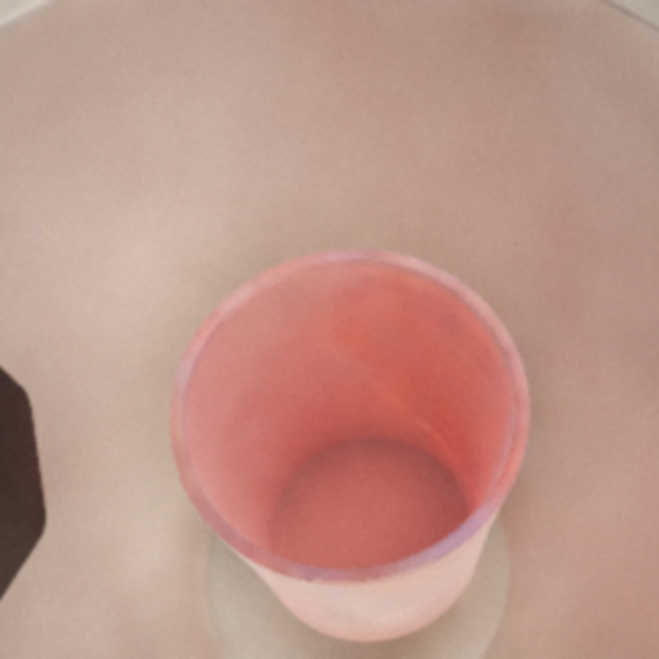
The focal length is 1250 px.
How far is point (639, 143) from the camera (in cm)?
18.2
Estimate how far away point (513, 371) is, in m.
0.150
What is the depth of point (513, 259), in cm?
20.0
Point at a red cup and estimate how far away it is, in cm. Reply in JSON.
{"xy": [314, 406], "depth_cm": 18.6}
